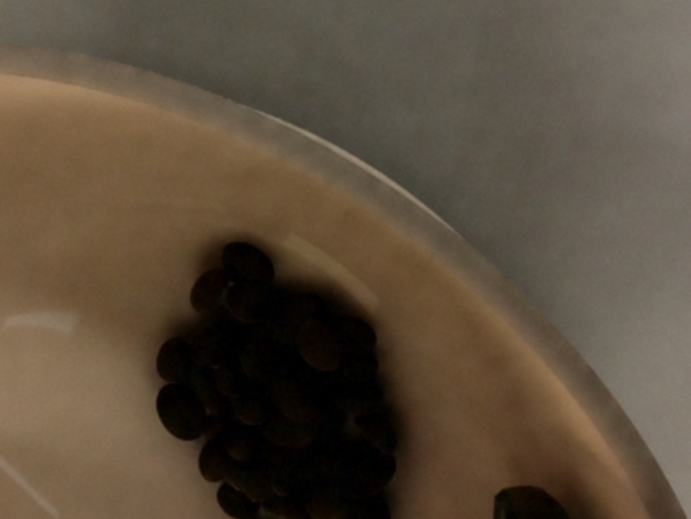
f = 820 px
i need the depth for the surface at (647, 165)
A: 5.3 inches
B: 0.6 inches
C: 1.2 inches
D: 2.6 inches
A: 5.3 inches
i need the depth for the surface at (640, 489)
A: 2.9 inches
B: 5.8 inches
A: 2.9 inches
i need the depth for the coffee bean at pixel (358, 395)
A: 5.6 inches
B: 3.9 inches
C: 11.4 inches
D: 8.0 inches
A: 5.6 inches
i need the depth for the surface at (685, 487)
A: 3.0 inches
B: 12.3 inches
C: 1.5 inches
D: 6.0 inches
D: 6.0 inches
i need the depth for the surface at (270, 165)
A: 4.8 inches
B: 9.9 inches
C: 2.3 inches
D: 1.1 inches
A: 4.8 inches
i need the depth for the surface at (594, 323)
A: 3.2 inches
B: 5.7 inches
B: 5.7 inches
